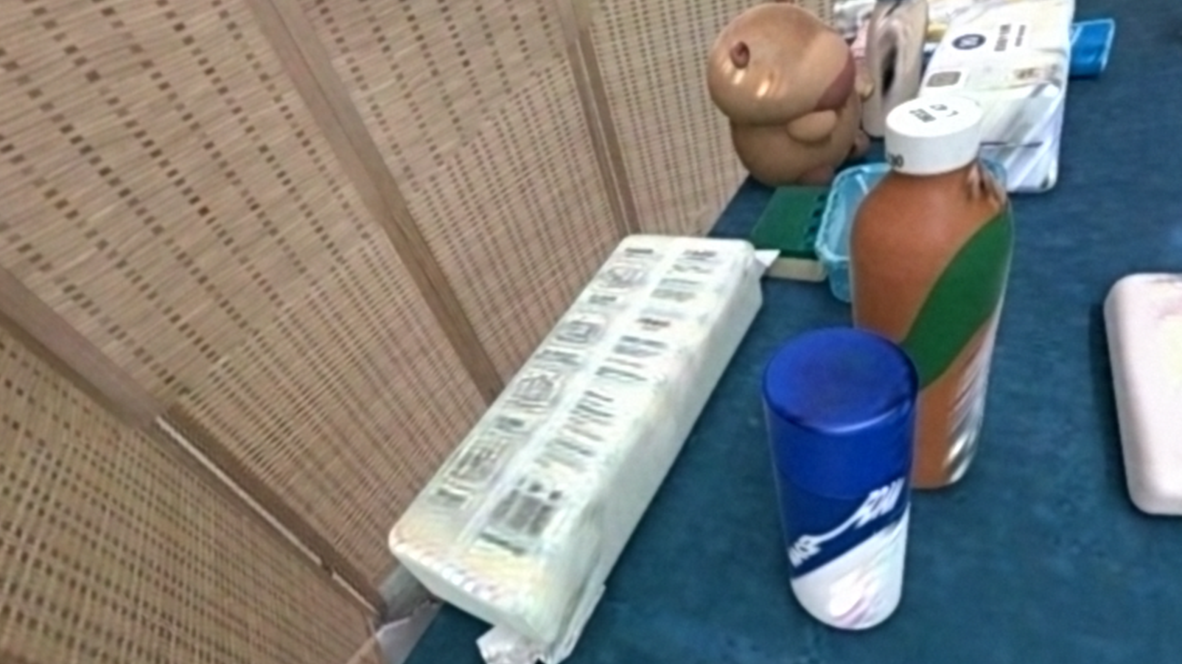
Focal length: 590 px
### What does the large white paper roll pack seen at (630,378) measure across?
a: 6.3 cm
b: 21.1 cm
c: 11.6 cm
d: 38.5 cm
c

### Length of the straight line joining the blue capped bottle seen at (823,545) and the large white paper roll pack seen at (630,378)?
a: 15.6 cm
b: 10.2 cm
c: 23.7 cm
d: 36.1 cm
a

### For this photo, is the large white paper roll pack seen at (630,378) or the blue capped bottle seen at (823,545) closer to the camera?
a: the large white paper roll pack
b: the blue capped bottle
b

